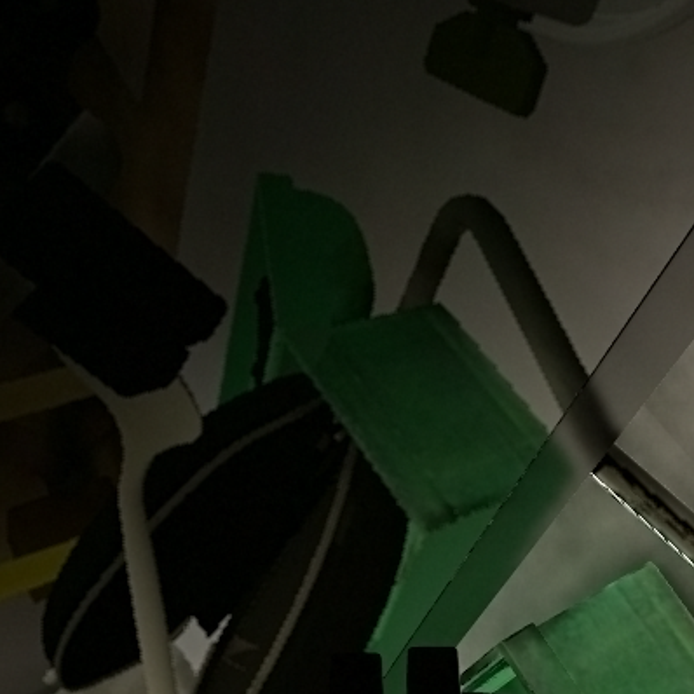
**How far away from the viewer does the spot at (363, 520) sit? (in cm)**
19.8 cm

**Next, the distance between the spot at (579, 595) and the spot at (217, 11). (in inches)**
11.1 in

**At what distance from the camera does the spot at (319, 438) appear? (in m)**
0.160 m

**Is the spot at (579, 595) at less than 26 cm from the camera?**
no

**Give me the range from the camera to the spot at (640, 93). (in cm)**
13.3 cm

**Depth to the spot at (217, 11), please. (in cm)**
8.7 cm

